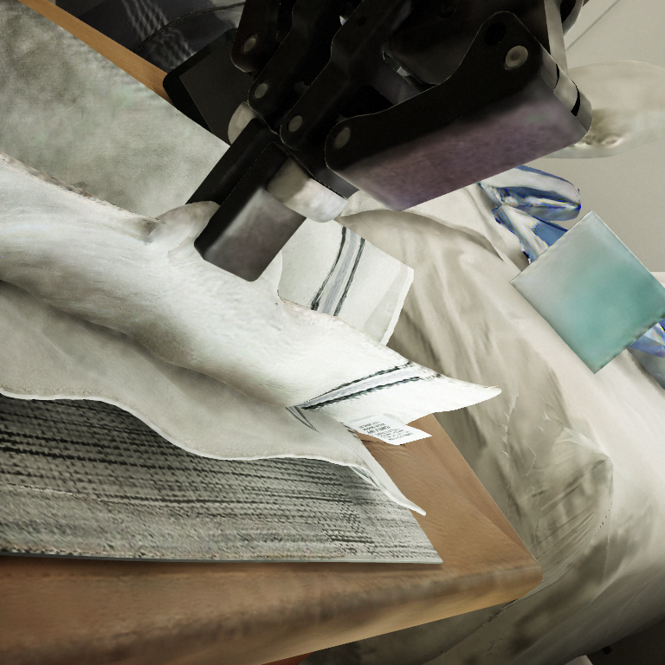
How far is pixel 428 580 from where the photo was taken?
38.7 cm

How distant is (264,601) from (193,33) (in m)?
0.868

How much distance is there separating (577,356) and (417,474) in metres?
0.514

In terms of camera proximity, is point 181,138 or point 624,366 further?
point 624,366

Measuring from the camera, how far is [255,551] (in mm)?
296

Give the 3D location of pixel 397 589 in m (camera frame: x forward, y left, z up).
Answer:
(0.361, -0.025, -0.100)

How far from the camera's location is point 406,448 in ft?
1.574

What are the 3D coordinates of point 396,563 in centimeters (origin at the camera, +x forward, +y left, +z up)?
(37.5, -2.6, -9.4)

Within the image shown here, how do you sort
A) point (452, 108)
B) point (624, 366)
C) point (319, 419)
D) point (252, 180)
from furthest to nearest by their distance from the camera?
point (624, 366) > point (319, 419) > point (252, 180) > point (452, 108)

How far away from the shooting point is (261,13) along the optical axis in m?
0.262

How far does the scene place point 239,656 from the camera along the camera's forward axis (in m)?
0.280

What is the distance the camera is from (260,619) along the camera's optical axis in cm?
28.0

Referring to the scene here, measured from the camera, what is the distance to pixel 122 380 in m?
0.279

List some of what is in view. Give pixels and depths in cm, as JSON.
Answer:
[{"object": "teal tissue box", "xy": [582, 270], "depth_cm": 92.8}]

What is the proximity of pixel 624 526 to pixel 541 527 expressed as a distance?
0.081 m

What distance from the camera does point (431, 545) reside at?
16.14 inches

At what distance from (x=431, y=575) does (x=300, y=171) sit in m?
0.217

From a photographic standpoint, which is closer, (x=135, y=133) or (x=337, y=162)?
(x=337, y=162)
